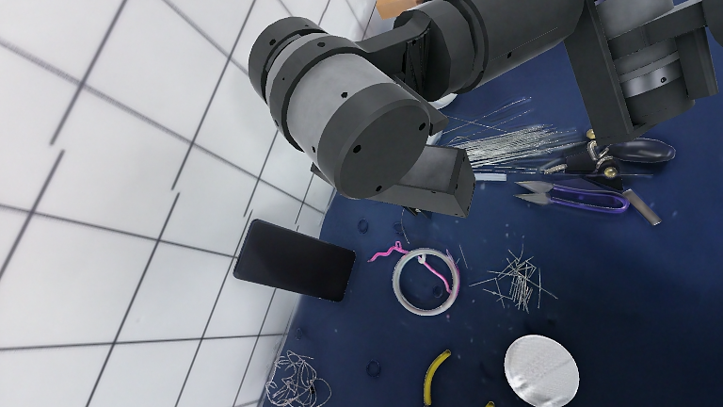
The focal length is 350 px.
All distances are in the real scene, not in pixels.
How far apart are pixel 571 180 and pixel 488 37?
31.0cm

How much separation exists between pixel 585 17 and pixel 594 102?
0.219 feet

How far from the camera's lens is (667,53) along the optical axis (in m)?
0.266

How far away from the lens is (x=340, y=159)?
153 millimetres

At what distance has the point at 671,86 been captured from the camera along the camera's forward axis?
0.270m

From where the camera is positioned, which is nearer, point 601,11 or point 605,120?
point 601,11

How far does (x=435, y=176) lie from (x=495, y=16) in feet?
0.454

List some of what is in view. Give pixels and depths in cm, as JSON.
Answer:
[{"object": "white ring", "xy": [426, 250], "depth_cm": 47.1}, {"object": "purple thread snips", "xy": [593, 195], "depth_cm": 41.9}, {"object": "flat grey-brown strip", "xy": [647, 213], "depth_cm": 39.2}, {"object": "white round lid", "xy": [530, 365], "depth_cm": 37.1}, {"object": "black phone", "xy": [302, 256], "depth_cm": 47.4}]

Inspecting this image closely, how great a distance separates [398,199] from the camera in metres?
0.376

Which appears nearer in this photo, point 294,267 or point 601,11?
point 601,11

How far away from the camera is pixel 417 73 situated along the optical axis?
216 mm

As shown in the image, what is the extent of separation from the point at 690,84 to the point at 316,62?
0.294 meters

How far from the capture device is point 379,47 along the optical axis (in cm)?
18.8

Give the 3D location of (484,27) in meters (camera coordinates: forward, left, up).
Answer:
(0.199, -0.071, 0.101)

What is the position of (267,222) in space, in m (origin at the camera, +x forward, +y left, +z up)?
(0.446, 0.121, -0.025)

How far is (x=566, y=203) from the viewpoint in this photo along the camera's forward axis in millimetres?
424

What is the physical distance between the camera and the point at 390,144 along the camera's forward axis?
0.545ft

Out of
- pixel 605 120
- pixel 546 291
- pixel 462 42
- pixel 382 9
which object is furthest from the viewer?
pixel 382 9
